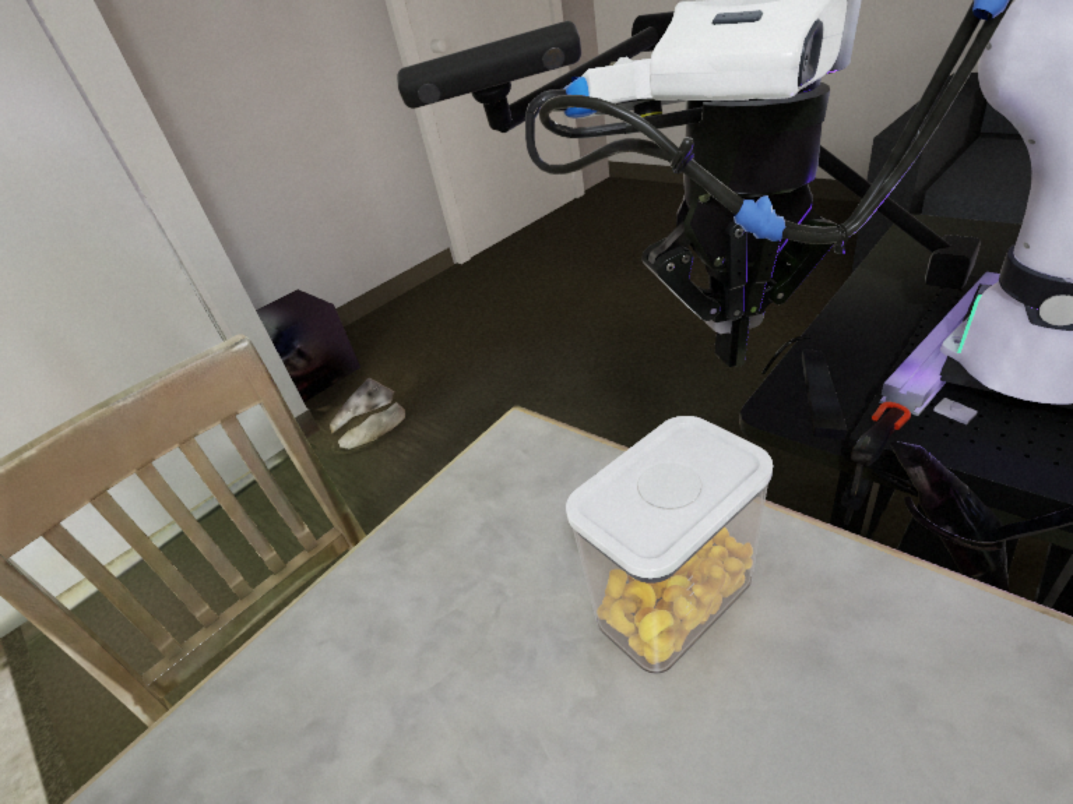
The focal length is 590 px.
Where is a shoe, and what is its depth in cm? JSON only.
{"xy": [368, 432], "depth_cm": 206.2}
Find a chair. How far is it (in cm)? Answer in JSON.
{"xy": [189, 402], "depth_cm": 85.6}
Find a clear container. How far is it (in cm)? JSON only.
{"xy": [633, 617], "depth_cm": 47.3}
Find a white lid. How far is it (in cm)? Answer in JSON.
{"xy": [679, 461], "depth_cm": 49.8}
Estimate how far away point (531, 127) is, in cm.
36.5
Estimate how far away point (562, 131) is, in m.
0.310
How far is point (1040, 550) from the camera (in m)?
1.350
